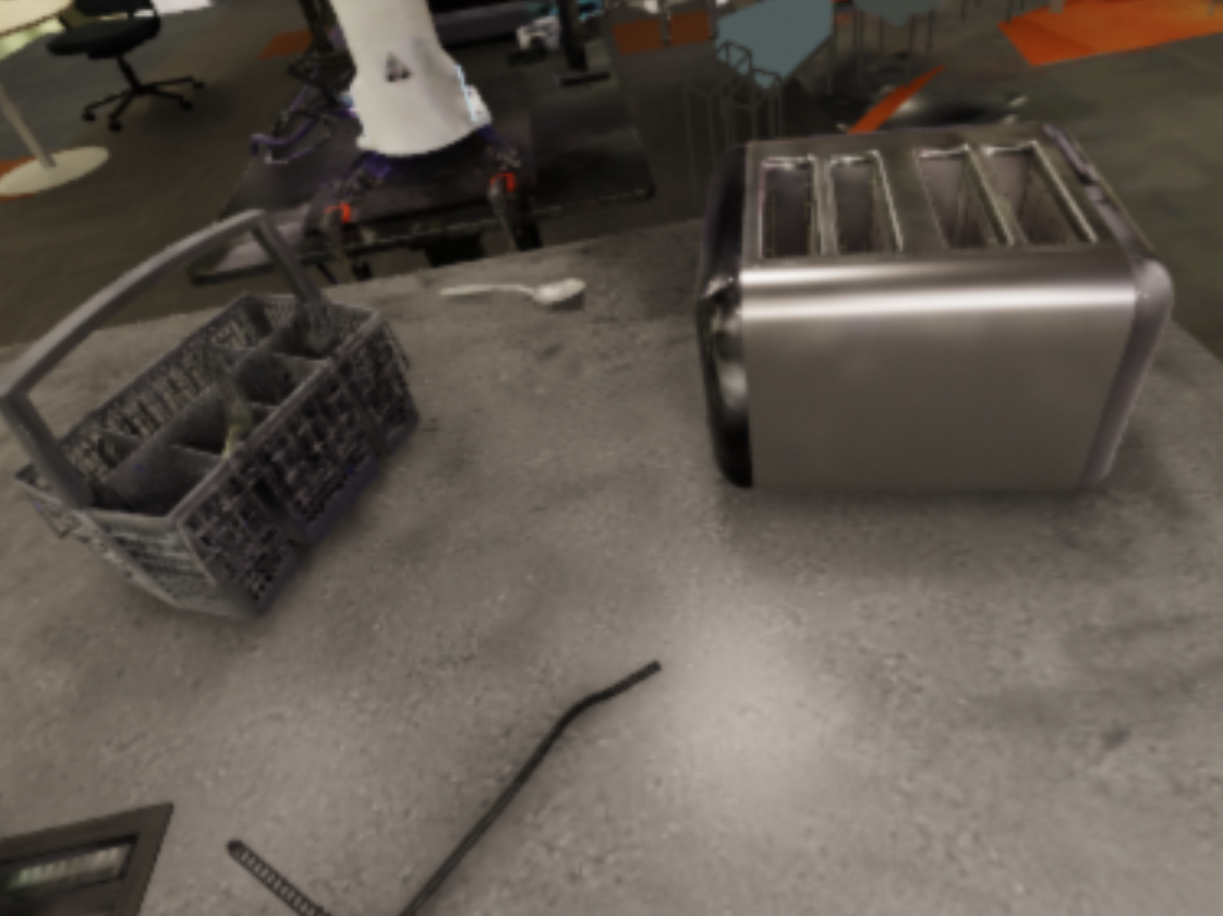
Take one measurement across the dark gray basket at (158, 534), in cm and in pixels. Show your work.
True size: about 22.5 cm
Edges: (83, 304), (333, 526)
Size in pixels = sqrt((333 - 83)^2 + (526 - 304)^2) = 334 px
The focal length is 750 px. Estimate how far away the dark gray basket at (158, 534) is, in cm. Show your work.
Depth = focal length * true size / size in pixels = 750 * 22.5 / 334 = 50.5 cm
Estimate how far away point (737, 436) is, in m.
0.52
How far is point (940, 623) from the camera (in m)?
0.47
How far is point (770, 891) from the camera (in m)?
0.38
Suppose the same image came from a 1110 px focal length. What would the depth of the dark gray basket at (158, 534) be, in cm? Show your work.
Depth = focal length * true size / size in pixels = 1110 * 22.5 / 334 = 74.8 cm
